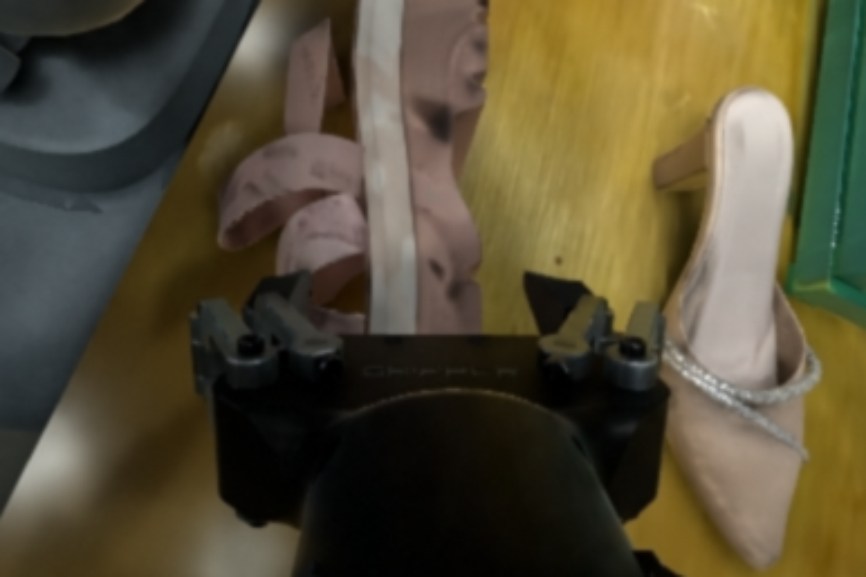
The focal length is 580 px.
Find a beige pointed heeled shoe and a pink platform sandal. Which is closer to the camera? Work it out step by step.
Beige pointed heeled shoe: pixel (714, 346), depth ≈ 35.0 cm
Pink platform sandal: pixel (398, 191), depth ≈ 24.0 cm
Depths: 24.0 < 35.0
Answer: pink platform sandal
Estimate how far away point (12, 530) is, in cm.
24.7
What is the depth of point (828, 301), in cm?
37.7
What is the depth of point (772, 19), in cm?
45.6
